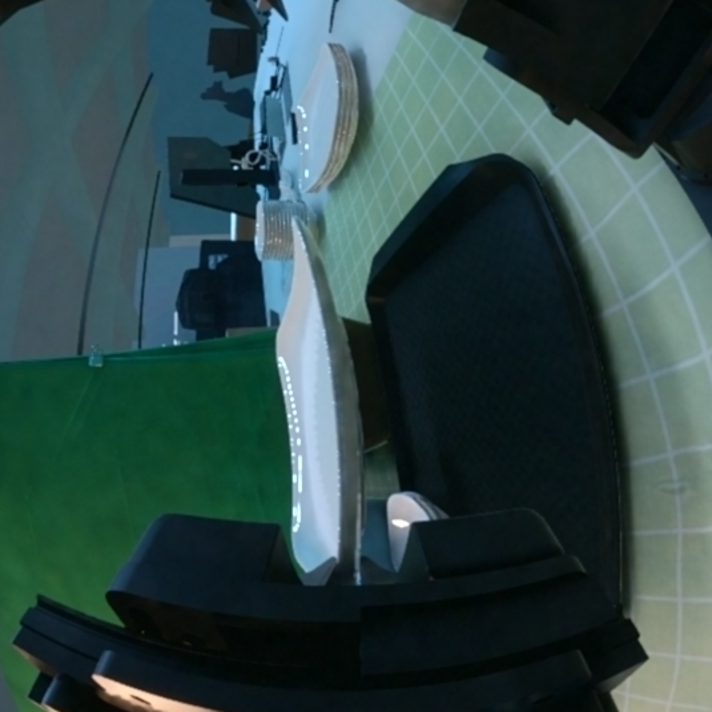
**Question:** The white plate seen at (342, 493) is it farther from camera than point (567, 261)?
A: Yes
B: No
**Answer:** B

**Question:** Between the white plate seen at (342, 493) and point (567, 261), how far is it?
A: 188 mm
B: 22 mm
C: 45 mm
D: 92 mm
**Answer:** A

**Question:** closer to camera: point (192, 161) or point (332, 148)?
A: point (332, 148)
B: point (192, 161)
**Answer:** A

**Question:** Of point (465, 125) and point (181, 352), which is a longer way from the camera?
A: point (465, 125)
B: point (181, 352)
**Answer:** B

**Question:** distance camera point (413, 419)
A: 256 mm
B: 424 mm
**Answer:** B

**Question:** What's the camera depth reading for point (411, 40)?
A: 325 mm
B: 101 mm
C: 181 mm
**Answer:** A

